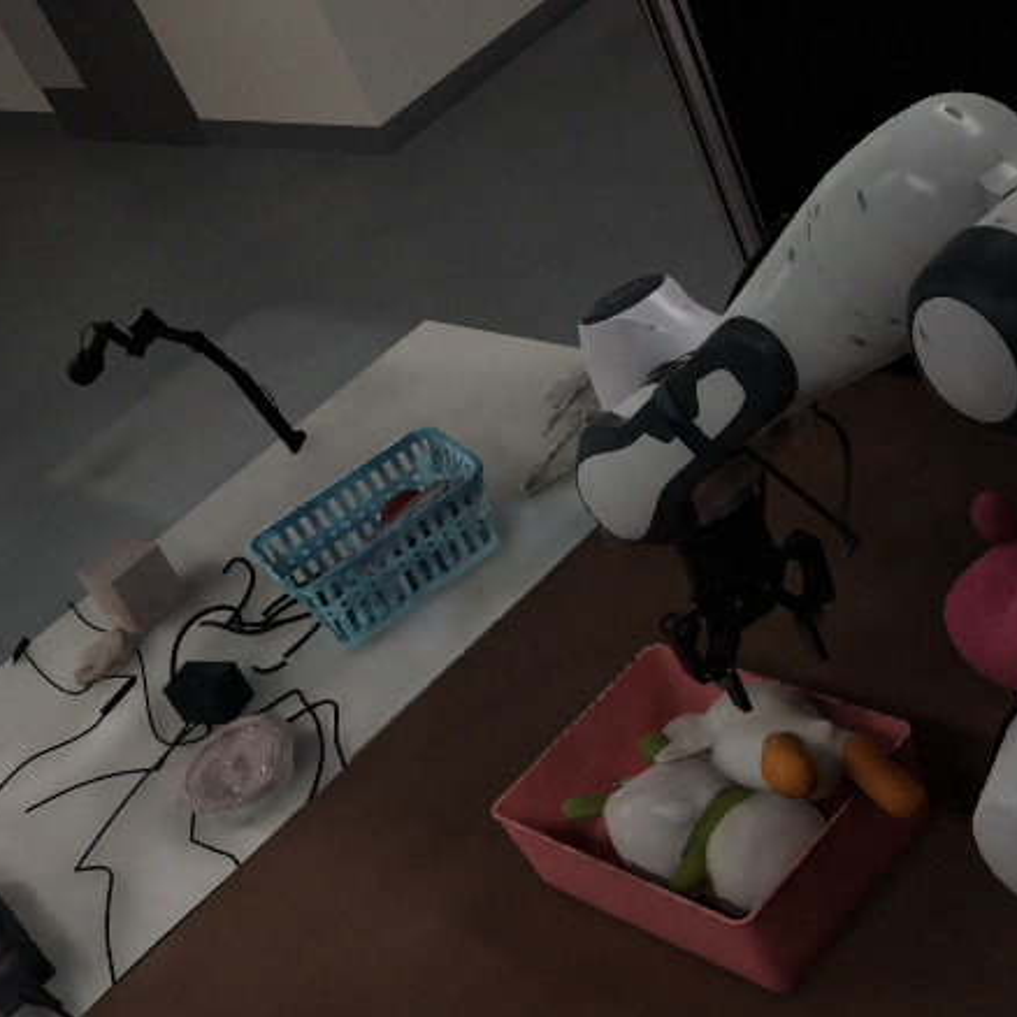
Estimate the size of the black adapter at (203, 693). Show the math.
True span ≈ 10.3 cm
Edge pixels: (165, 693), (254, 693)
Span in pixels = 254 - 165 = 89 px
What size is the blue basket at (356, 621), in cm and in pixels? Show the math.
True span ≈ 26.3 cm
Edge pixels: (294, 597), (482, 468)
Span in pixels = √((482 - 294)² + (597 - 468)²) = 228 px
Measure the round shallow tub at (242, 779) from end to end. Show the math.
True span ≈ 14.2 cm
Edge pixels: (183, 807), (294, 733)
Span in pixels = √((294 - 183)² + (807 - 733)²) = 133 px
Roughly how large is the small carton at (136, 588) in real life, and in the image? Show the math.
True span ≈ 12.2 cm
Edge pixels: (107, 548), (162, 622)
Span in pixels = √((162 - 107)² + (622 - 548)²) = 92 px
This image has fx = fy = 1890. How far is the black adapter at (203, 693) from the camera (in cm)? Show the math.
Depth = focal length · true span / span in pixels = 1890 · 10.3 / 89 = 218.7 cm
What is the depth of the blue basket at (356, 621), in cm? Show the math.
Depth = focal length · true span / span in pixels = 1890 · 26.3 / 228 = 218.0 cm
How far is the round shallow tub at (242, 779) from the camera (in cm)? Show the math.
Depth = focal length · true span / span in pixels = 1890 · 14.2 / 133 = 201.8 cm
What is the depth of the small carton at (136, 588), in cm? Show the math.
Depth = focal length · true span / span in pixels = 1890 · 12.2 / 92 = 250.6 cm
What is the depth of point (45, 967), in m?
1.948
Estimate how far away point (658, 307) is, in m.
1.302
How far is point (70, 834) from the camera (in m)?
2.146
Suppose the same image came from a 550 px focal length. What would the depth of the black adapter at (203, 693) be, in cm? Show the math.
Depth = focal length · true span / span in pixels = 550 · 10.3 / 89 = 63.7 cm
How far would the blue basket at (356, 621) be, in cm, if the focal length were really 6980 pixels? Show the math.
Depth = focal length · true span / span in pixels = 6980 · 26.3 / 228 = 805.1 cm
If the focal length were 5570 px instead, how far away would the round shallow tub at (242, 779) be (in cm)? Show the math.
Depth = focal length · true span / span in pixels = 5570 · 14.2 / 133 = 594.7 cm
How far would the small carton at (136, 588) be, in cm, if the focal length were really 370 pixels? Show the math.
Depth = focal length · true span / span in pixels = 370 · 12.2 / 92 = 49.1 cm
